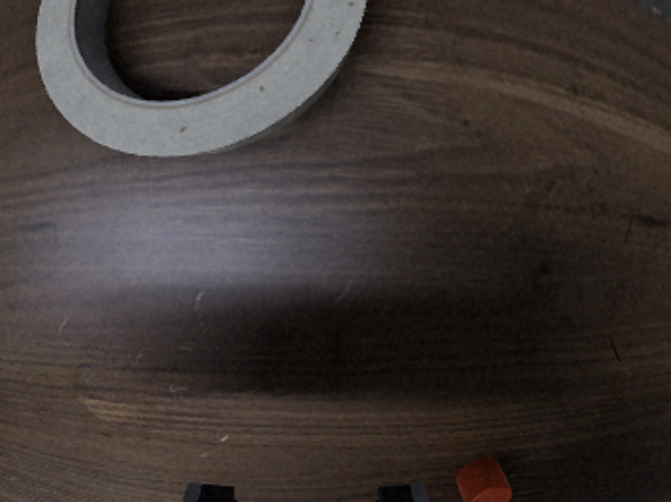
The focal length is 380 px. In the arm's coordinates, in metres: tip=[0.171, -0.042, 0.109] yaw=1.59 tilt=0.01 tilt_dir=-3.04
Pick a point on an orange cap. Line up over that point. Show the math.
Orange cap: pixel (487, 495)
Going straight down, the gripper lands at: (307, 397)
Gap right in the image ≈ 0.094 m
Gap up in the image ≈ -0.053 m
Image right, in the arm's axes = (cos(yaw), sin(yaw)) = (cos(1.59), sin(1.59)) = (-0.019, 1.000)
Image up, in the arm's axes = (-sin(yaw), cos(yaw)) = (-1.000, -0.019)
Move = gap right × image right + gap up × image up = 0.094 × (-0.019, 1.000) + (-0.053) × (-1.000, -0.019) = (0.051, 0.095) m
New position = tip + move = (0.171, -0.042) + (0.051, 0.095) = (0.222, 0.053) m
Distance to move = √(0.051² + 0.095²) = 0.108 m
Lined up already (within 0.02 m)? 0.108 ≥ 0.02, so no
